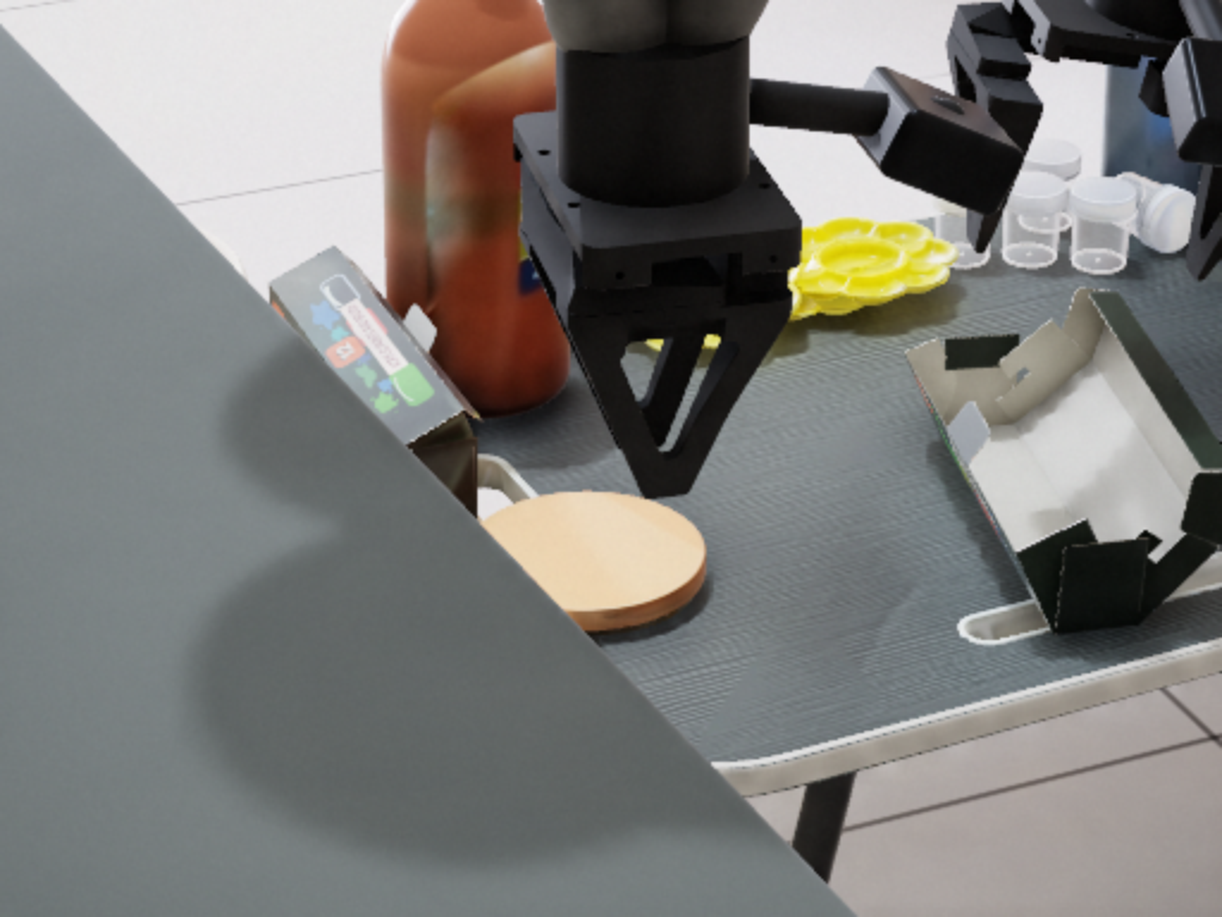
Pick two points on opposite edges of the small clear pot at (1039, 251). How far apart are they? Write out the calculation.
Actual size ~ 2.5 cm
Edges: (1002, 238), (1059, 240)
Apparent size = sqrt((1059 - 1002)**2 + (240 - 238)**2) = 57 px
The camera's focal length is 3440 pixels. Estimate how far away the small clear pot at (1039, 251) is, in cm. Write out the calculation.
Distance = focal length * actual size / apparent size = 3440 * 2.5 / 57 = 150.9 cm
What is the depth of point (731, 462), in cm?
137.7
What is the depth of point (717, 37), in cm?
98.1
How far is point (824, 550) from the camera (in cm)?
131.4
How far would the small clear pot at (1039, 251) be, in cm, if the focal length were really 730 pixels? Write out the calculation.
Distance = focal length * actual size / apparent size = 730 * 2.5 / 57 = 32.0 cm
